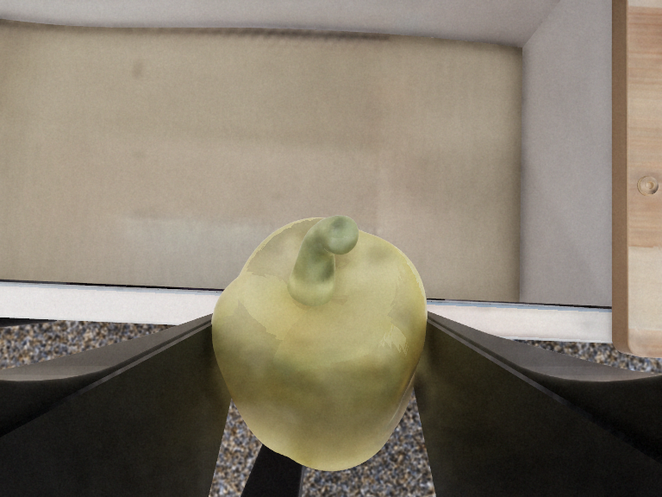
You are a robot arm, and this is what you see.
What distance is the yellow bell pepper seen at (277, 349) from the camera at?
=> 88 mm.
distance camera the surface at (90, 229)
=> 282 mm.
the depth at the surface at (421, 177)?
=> 280 mm.
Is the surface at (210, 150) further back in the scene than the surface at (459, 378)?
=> Yes.
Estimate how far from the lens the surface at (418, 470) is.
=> 686 mm.
